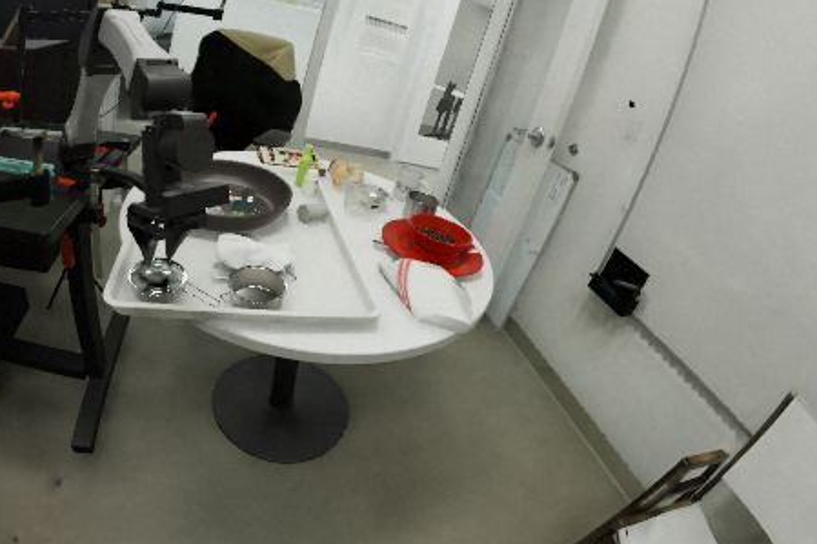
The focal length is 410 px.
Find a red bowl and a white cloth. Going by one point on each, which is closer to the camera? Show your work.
Red bowl: at (444, 226), depth ≈ 105.7 cm
White cloth: at (241, 250), depth ≈ 66.0 cm
Compare the depths: 66.0 < 105.7
Answer: white cloth
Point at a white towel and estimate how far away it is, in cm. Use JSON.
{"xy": [443, 299], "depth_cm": 73.9}
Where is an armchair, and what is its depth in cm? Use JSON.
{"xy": [788, 495], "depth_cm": 57.9}
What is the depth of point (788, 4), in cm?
77.7
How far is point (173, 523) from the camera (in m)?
0.753
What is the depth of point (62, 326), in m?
1.128
